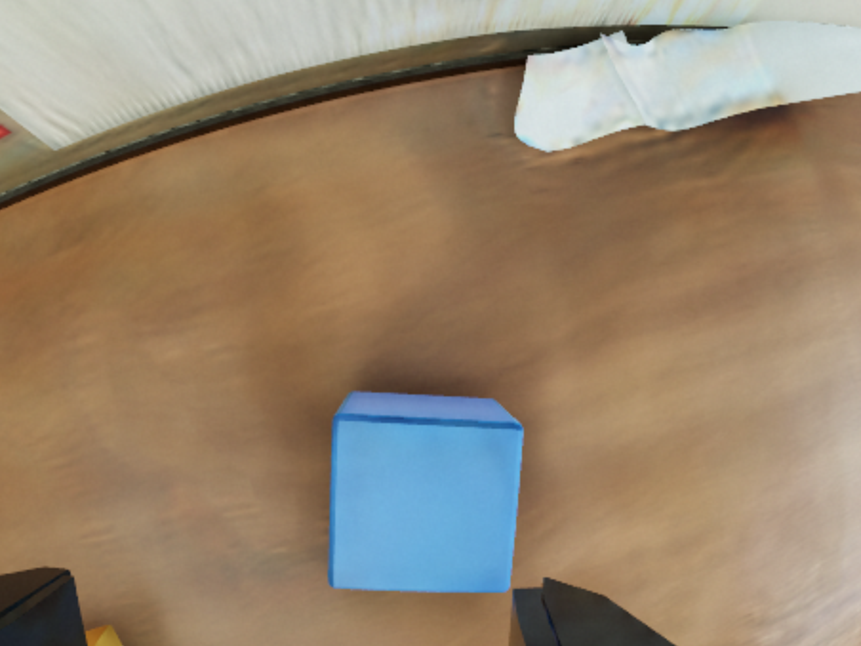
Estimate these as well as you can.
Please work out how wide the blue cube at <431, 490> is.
approx. 2.9cm

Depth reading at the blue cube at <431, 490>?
approx. 9.6cm

